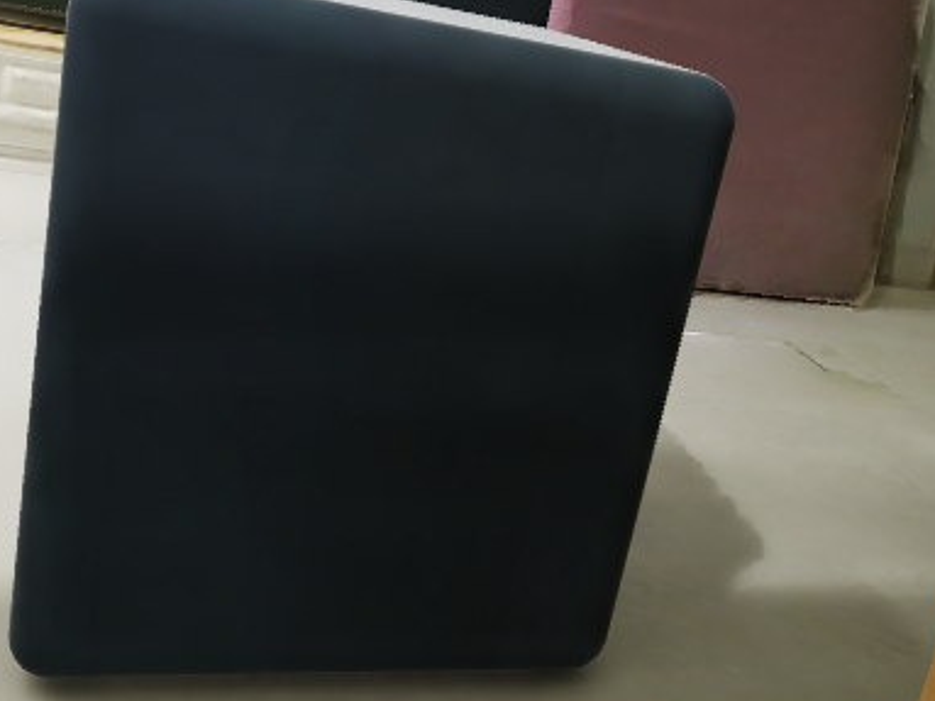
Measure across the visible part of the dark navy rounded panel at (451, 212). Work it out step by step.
Real size ≈ 38.7 cm
Endpoints: (51, 174), (707, 237)
Size in pixels = √((707 - 51)² + (237 - 174)²) = 659 px
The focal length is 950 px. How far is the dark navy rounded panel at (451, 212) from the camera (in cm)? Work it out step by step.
Distance = focal length · real size / size in pixels = 950 · 38.7 / 659 = 55.8 cm
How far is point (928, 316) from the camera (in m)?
2.004
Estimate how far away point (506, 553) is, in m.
0.642
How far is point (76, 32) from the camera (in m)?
0.498
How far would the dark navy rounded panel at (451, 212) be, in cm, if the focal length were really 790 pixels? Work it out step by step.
Distance = focal length · real size / size in pixels = 790 · 38.7 / 659 = 46.4 cm
